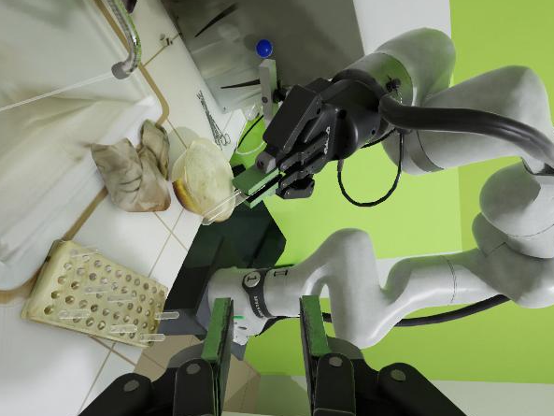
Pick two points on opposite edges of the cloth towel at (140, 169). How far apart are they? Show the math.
True size ≈ 15.0 cm
Opposite edges: (126, 137), (159, 211)
Size in the image = sqrt((159 - 126)^2 + (211 - 137)^2) = 81 px
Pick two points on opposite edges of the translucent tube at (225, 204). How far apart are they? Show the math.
True size ≈ 4.9 cm
Opposite edges: (200, 222), (244, 192)
Size in the image = sqrt((244 - 200)^2 + (222 - 192)^2) = 53 px
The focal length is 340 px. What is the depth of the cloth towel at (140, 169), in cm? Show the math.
Depth = focal length * true size / size in the image = 340 * 15.0 / 81 = 63.0 cm
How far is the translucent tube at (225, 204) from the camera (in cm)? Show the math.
Depth = focal length * true size / size in the image = 340 * 4.9 / 53 = 31.4 cm
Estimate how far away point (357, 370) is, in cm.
11.5
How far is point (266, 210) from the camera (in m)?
1.225
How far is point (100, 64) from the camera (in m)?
0.666
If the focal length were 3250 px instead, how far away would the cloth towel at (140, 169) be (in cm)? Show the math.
Depth = focal length * true size / size in the image = 3250 * 15.0 / 81 = 601.9 cm
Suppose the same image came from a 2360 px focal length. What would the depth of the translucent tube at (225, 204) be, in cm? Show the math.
Depth = focal length * true size / size in the image = 2360 * 4.9 / 53 = 218.2 cm
